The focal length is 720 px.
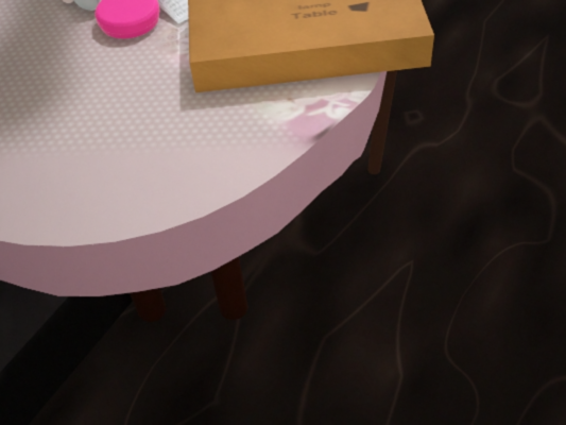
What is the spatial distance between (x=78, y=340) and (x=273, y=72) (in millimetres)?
871

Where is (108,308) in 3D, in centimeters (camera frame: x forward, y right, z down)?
(166.4, -40.2, 22.2)

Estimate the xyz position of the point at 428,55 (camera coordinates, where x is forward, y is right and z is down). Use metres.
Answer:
(1.033, 0.208, -0.224)

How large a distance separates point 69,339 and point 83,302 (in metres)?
0.088

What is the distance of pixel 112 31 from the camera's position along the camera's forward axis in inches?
44.22

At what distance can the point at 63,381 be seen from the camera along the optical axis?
5.289 feet

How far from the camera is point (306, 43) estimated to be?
101.2 centimetres

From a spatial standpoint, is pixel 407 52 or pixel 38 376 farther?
pixel 38 376

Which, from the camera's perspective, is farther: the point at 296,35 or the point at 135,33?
the point at 135,33

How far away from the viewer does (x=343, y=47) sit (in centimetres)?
100.7

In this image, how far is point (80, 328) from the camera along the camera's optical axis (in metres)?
1.592

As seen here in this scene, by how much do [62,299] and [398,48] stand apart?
895 mm

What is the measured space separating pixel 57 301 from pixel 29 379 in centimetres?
17.3

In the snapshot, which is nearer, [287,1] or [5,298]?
[287,1]

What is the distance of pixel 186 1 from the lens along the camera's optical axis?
1167 mm

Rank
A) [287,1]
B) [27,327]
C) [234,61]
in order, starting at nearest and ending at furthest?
1. [234,61]
2. [287,1]
3. [27,327]

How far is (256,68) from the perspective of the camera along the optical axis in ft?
3.346

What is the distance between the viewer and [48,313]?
1486 mm

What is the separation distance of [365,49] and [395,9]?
0.090 metres

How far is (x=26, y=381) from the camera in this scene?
149.2cm

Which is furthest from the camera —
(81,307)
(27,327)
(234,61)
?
(81,307)

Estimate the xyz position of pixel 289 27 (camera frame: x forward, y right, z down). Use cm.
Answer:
(103.8, 0.9, -26.7)

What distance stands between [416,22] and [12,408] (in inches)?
43.55
